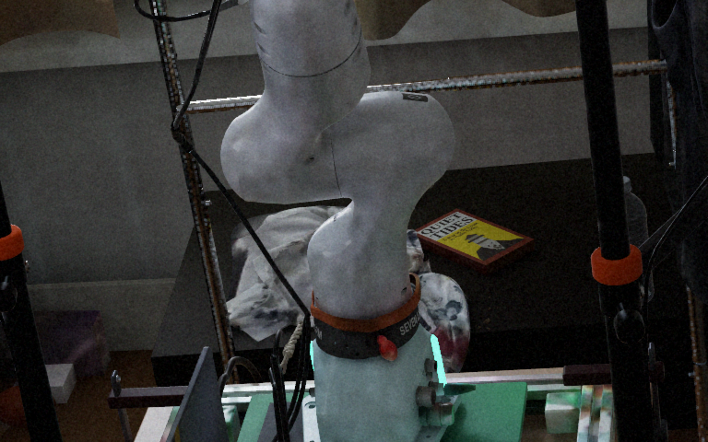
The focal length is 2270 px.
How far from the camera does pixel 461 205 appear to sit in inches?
148.53

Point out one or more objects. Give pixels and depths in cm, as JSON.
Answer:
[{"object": "rope cord", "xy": [297, 331], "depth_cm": 344.8}, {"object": "dark grey panel", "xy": [195, 404], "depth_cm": 239.9}, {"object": "clothes rack", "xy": [229, 354], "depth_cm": 342.0}, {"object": "yellow book", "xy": [480, 250], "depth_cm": 358.1}]

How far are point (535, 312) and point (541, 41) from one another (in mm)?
729

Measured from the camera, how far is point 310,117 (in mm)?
2362

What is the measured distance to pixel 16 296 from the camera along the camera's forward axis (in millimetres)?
2277

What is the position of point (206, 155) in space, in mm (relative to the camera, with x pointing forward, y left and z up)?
(4210, 272, 122)

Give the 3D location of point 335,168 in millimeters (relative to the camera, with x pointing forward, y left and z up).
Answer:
(2449, 20, 57)

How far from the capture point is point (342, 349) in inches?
99.99

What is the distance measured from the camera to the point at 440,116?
2456 millimetres

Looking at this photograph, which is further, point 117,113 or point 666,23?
point 117,113

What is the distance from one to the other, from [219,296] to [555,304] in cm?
50.8

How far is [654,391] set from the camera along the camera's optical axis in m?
2.623

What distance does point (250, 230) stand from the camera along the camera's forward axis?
260.4 centimetres

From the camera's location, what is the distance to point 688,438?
388.3 cm

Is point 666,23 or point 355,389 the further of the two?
point 666,23

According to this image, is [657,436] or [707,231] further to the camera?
[707,231]

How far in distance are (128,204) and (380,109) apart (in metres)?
1.897

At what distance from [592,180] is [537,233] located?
19.1 cm
